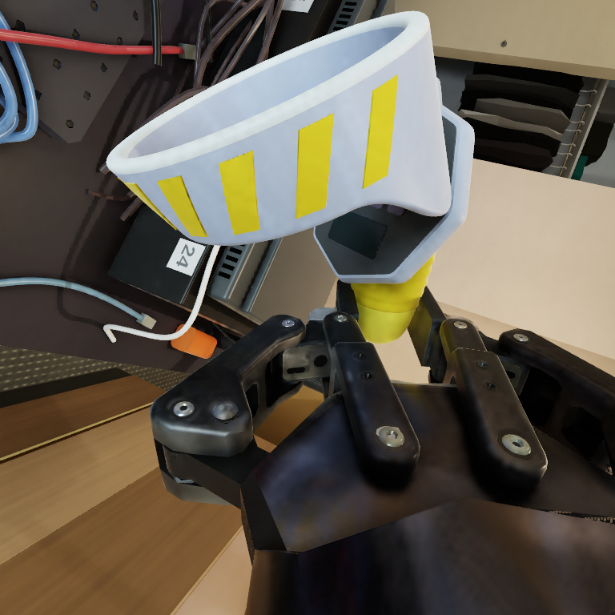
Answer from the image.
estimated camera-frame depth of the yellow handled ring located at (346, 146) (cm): 6.8
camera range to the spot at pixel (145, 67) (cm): 30.9
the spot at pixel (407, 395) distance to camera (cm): 9.5
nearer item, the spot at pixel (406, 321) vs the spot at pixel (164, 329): spot at pixel (406, 321)
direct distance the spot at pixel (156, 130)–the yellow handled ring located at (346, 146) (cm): 7.5
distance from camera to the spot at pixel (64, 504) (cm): 70.8
